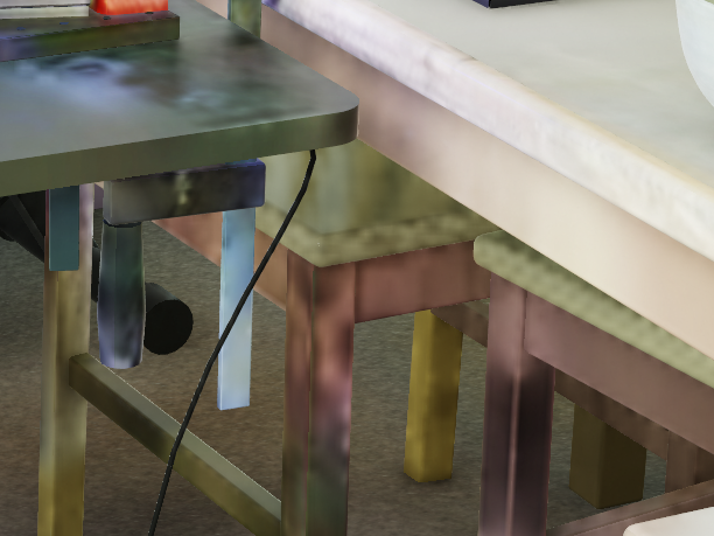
camera depth of the spot at 384,147:
1.74 meters
camera depth of the spot at 543,473:
2.28 meters
camera depth of the spot at 113,535:
2.76 meters
camera depth of the spot at 280,304:
2.28 meters
camera depth of the spot at 688,97:
1.55 meters
camera depth of the spot at 417,91:
1.63 meters
depth to the spot at 211,196:
1.75 meters
est. distance the spot at 113,535 to the spot at 417,91:
1.20 meters
